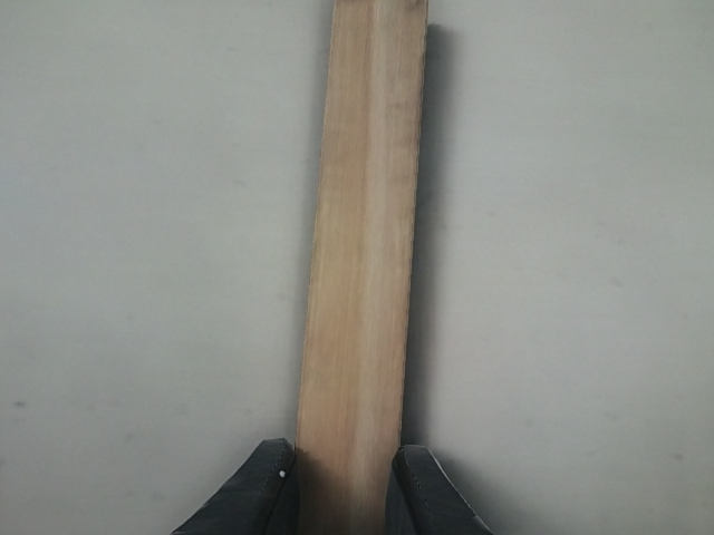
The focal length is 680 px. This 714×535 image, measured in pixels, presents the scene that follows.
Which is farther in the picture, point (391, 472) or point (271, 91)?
point (271, 91)

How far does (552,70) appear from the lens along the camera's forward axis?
0.448 ft

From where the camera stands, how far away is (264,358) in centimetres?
12.5

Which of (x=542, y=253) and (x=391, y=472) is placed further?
(x=542, y=253)

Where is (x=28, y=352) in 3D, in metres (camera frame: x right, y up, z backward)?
(-0.060, -0.016, -0.124)

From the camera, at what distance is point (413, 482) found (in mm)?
99

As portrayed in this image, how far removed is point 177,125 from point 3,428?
0.064m

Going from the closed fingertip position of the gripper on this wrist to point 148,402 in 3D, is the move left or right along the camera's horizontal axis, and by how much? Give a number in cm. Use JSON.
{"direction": "left", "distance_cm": 3.5}

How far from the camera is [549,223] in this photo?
131mm

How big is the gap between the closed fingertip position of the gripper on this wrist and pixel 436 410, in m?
0.021

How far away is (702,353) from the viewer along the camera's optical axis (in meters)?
0.126

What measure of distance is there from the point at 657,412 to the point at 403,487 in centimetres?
5.4

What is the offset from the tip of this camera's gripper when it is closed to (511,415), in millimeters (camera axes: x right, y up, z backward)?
(30, 11, -6)

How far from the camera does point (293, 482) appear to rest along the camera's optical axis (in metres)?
0.105

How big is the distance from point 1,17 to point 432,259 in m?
0.099

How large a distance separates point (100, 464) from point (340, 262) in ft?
0.182

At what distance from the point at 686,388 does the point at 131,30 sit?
0.127 metres

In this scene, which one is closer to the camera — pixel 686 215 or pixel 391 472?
pixel 391 472

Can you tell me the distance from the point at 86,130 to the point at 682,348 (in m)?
0.120

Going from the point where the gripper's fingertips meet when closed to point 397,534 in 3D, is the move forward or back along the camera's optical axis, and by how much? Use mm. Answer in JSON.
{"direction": "back", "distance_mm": 18}

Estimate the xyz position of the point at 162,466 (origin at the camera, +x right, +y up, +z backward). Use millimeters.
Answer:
(-34, -35, -121)

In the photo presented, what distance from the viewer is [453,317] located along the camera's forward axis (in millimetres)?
127

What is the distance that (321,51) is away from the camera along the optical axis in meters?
0.137

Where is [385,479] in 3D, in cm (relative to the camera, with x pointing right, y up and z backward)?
(0.5, -3.5, -11.3)

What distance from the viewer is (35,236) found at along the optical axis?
128 millimetres
